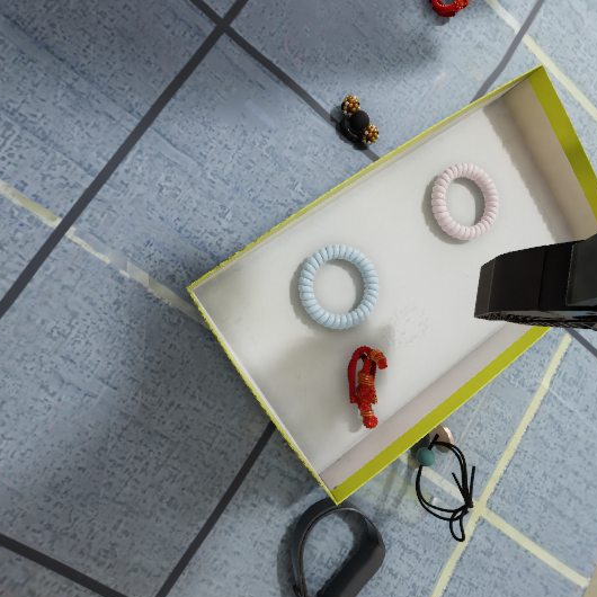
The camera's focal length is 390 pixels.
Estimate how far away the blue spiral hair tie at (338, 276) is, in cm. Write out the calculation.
Actual size ≈ 5.4 cm
Edges: (338, 245), (338, 328)
Size in the image = 328 − 245 = 83 px
Distance = focal length × actual size / size in the image = 390 × 5.4 / 83 = 25.4 cm
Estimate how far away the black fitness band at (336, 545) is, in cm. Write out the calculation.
Actual size ≈ 6.7 cm
Edges: (296, 595), (364, 512)
Size in the image = √((364 − 296)² + (595 − 512)²) = 107 px
Distance = focal length × actual size / size in the image = 390 × 6.7 / 107 = 24.4 cm
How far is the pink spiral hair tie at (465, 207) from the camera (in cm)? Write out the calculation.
Actual size ≈ 5.4 cm
Edges: (465, 163), (465, 239)
Size in the image = 239 − 163 = 76 px
Distance = focal length × actual size / size in the image = 390 × 5.4 / 76 = 27.7 cm
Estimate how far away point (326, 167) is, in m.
0.267
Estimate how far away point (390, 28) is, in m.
0.280
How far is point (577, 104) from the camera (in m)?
0.323
